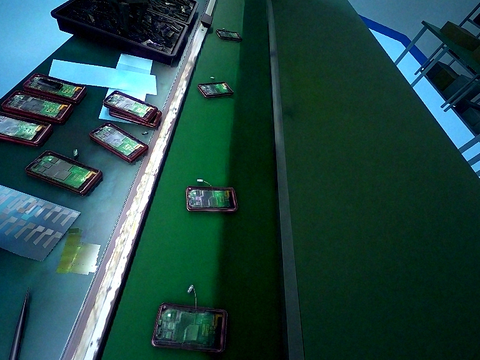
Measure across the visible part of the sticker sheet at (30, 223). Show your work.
Real span ≈ 9.6 cm
Edge pixels: (20, 255), (40, 198)
Span in the image = √((40 - 20)² + (255 - 198)²) = 60 px
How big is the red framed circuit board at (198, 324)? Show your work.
Real span ≈ 10.9 cm
Edge pixels: (155, 320), (226, 327)
Span in the image = √((226 - 155)² + (327 - 320)²) = 71 px
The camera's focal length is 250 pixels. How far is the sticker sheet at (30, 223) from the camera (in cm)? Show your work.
Distance = focal length · real span / span in the image = 250 · 9.6 / 60 = 40.0 cm
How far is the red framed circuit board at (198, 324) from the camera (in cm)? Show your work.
Distance = focal length · real span / span in the image = 250 · 10.9 / 71 = 38.4 cm
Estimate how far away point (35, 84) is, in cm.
55.4
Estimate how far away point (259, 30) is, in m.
1.250
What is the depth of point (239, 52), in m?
1.027
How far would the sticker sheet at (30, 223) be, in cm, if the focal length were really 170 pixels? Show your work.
Distance = focal length · real span / span in the image = 170 · 9.6 / 60 = 27.2 cm
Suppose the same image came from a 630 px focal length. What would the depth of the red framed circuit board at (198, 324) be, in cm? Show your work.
Distance = focal length · real span / span in the image = 630 · 10.9 / 71 = 96.7 cm
